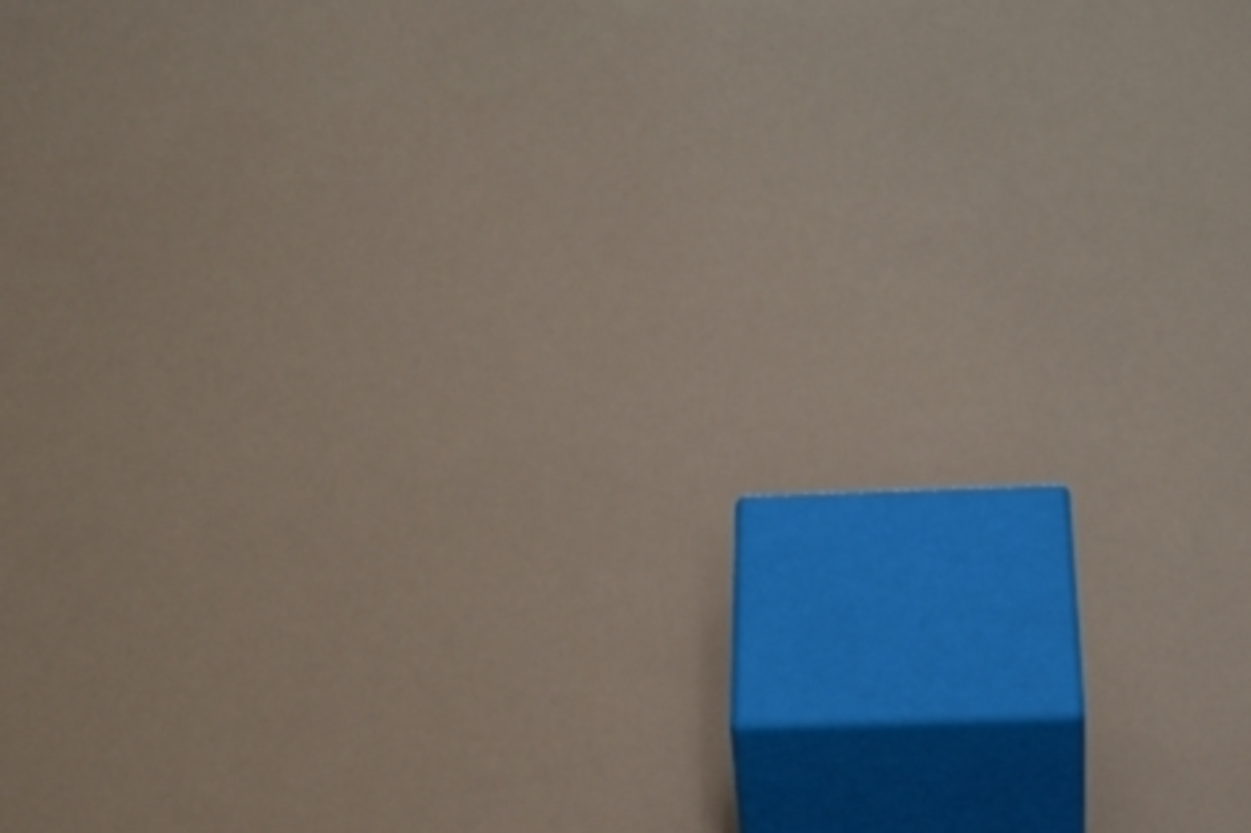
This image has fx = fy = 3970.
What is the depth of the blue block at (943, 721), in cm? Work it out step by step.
Real span ≈ 5.0 cm
Edges: (730, 728), (1083, 717)
Span in pixels = √((1083 - 730)² + (728 - 717)²) = 353 px
Distance from the camera = focal length · real span / span in pixels = 3970 · 5.0 / 353 = 56.2 cm
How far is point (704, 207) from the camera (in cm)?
73.2
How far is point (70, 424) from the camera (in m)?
0.699
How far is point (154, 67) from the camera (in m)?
0.776
